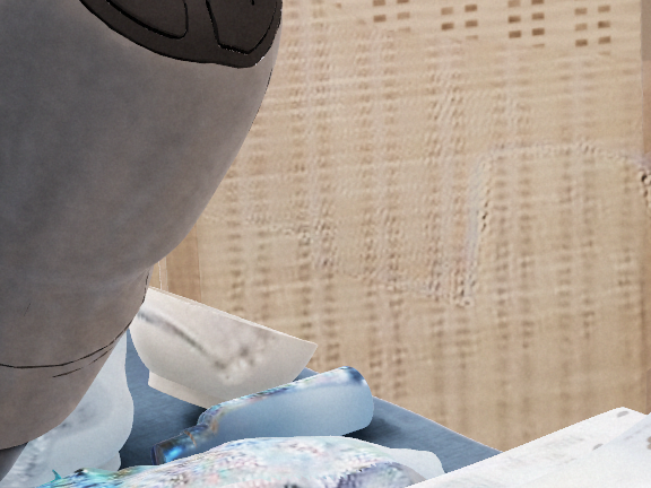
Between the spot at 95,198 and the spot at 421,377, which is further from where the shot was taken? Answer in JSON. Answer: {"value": "spot at 421,377"}
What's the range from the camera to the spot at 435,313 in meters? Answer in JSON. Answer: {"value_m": 2.23}
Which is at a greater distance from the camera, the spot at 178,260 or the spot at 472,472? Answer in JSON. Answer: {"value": "spot at 178,260"}
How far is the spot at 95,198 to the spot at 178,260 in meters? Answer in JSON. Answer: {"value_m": 1.59}
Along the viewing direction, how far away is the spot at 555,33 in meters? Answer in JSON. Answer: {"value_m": 2.17}
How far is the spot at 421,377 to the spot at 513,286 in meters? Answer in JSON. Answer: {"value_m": 0.12}
